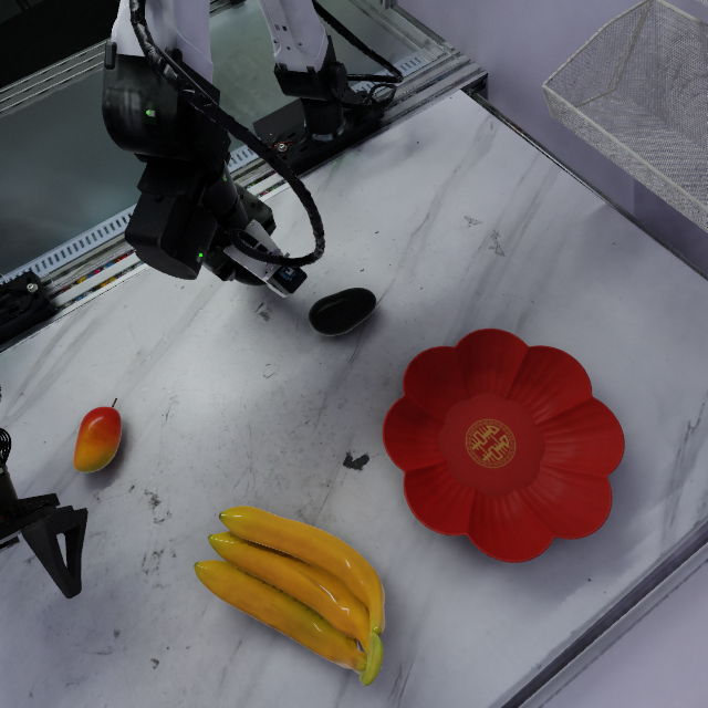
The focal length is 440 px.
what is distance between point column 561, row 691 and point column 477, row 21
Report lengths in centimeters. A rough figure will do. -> About 96 cm
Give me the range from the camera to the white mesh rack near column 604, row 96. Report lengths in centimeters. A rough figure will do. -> About 57 cm
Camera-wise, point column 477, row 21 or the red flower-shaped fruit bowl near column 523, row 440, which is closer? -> The red flower-shaped fruit bowl near column 523, row 440
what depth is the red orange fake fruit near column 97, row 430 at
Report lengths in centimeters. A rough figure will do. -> About 53 cm
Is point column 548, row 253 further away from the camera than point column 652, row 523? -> Yes
